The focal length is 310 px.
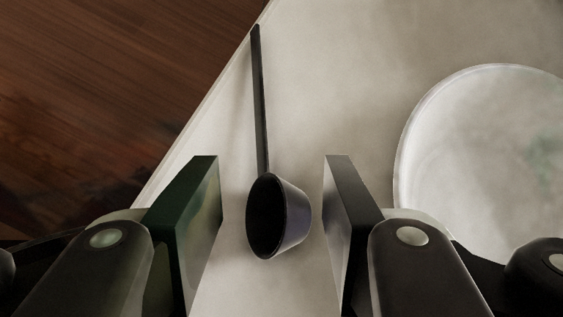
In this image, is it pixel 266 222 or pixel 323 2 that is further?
pixel 323 2

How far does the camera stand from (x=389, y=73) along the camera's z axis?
0.18m

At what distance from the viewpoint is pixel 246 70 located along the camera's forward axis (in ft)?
0.54

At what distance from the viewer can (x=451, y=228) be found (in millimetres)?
155

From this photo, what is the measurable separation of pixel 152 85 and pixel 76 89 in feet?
0.80

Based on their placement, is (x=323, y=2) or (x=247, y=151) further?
(x=323, y=2)

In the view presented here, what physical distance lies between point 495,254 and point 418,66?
0.11 metres

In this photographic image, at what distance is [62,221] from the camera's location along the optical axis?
936 mm

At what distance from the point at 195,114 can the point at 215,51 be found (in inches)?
43.71

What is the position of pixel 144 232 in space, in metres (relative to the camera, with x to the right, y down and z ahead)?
(-0.021, 0.011, 0.047)

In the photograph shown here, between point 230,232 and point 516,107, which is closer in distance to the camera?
point 230,232

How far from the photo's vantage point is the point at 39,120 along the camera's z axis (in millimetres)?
1000

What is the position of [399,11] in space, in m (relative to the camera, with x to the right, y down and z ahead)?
(0.074, -0.093, 0.194)

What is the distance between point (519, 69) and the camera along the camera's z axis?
0.15 metres

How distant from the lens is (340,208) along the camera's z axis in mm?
63

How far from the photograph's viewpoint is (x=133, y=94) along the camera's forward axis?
1076mm

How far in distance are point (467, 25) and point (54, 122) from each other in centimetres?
118.3
